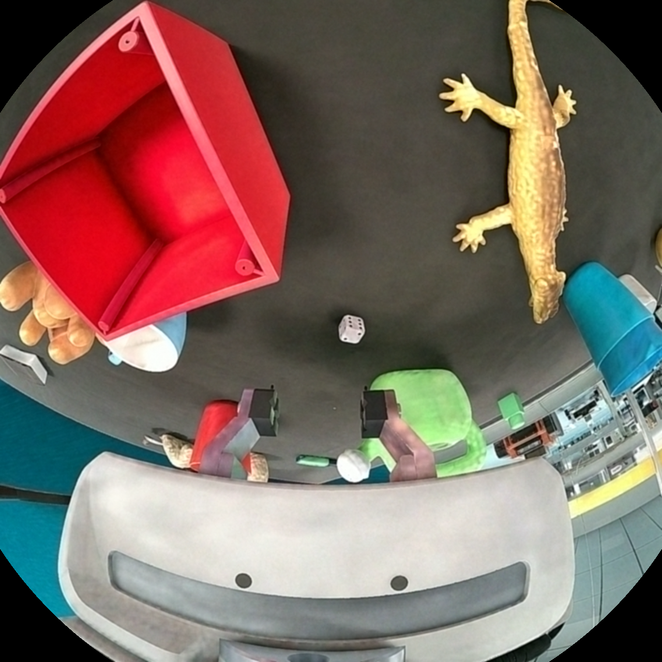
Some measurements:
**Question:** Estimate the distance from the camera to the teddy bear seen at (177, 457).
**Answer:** 39.6 centimetres

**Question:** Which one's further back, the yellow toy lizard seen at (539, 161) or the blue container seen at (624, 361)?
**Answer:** the blue container

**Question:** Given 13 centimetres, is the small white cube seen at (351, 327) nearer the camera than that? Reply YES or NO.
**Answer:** NO

